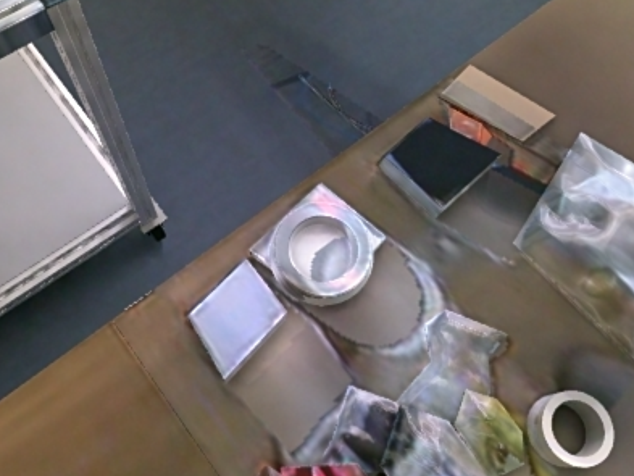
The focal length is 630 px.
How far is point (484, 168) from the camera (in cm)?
73.2
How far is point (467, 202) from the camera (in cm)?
75.8
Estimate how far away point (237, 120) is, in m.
1.64
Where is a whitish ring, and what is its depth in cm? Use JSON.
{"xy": [321, 226], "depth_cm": 71.8}
